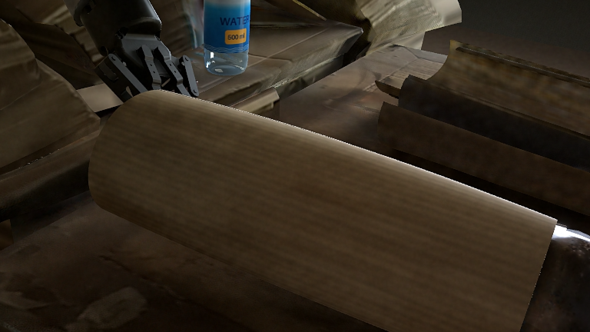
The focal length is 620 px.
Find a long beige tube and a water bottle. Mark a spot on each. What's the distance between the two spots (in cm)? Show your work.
Long beige tube: pixel (319, 200), depth ≈ 48.4 cm
Water bottle: pixel (229, 55), depth ≈ 86.5 cm
Gap in the image plane ≈ 21.2 cm
Depth gap = 86.5 − 48.4 = 38.1 cm
Total distance = √(gap in the image plane² + depth gap²) = √(21.2² + 38.1²) = 43.6 cm
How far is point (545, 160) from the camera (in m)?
0.692
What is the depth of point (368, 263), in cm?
46.0
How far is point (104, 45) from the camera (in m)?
0.650
